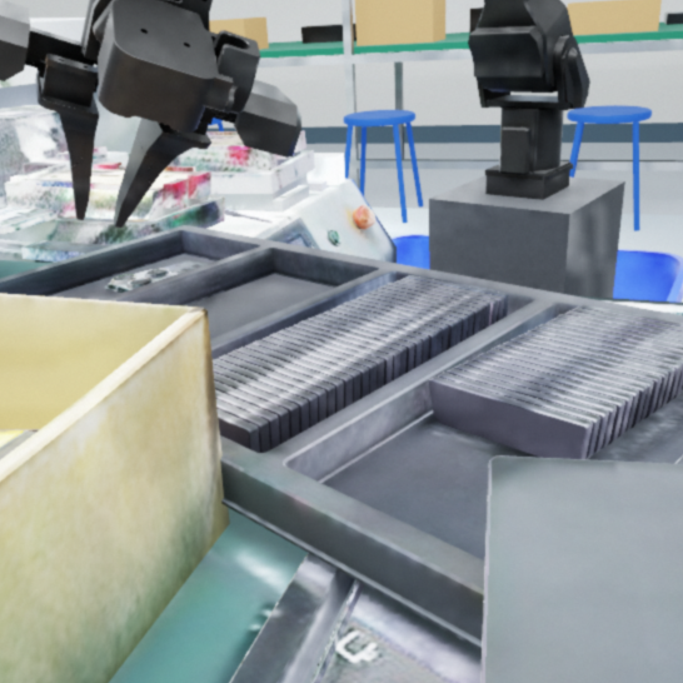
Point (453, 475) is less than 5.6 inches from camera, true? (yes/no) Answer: No.
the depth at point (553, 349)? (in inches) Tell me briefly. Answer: Point (553, 349) appears at a camera distance of 12.3 inches.
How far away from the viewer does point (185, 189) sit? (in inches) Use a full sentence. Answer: From where the picture was taken, point (185, 189) is about 27.7 inches away.
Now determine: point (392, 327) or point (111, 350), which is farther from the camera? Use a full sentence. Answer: Given point (392, 327) and point (111, 350), the farther one from the lens is point (392, 327).
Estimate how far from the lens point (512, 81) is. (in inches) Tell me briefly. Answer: The image puts point (512, 81) at a depth of 26.3 inches.
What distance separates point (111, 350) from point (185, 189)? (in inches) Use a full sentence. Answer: In the real scene, point (111, 350) and point (185, 189) are separated by 18.7 inches, point to point.
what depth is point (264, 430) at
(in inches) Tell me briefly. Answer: The distance from the camera to point (264, 430) is 10.9 inches.
